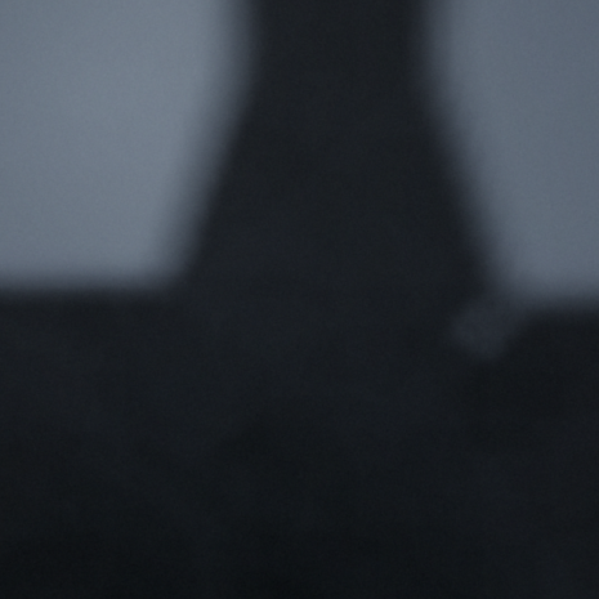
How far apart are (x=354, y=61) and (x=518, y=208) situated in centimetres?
3.1

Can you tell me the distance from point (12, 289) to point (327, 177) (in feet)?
0.156

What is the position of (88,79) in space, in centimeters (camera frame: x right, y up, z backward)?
(-2.8, 2.9, -14.6)

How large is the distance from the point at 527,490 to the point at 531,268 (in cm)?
3.5

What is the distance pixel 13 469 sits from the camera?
161mm

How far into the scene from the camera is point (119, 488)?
16.2 cm

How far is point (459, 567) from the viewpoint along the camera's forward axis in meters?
0.168

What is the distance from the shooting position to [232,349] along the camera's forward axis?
15.7 cm

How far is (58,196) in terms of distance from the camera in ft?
0.491

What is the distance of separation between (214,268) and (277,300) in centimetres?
1.0

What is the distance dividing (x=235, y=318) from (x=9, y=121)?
4.1cm

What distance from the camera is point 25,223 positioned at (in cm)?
15.1

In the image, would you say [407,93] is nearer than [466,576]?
Yes

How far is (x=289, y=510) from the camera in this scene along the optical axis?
0.540 ft

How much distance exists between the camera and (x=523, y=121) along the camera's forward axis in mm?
150

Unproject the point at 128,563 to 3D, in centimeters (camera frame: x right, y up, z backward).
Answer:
(-2.7, -4.1, -16.6)

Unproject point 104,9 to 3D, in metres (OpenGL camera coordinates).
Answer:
(-0.026, 0.038, -0.143)

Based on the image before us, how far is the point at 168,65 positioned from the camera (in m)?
0.146
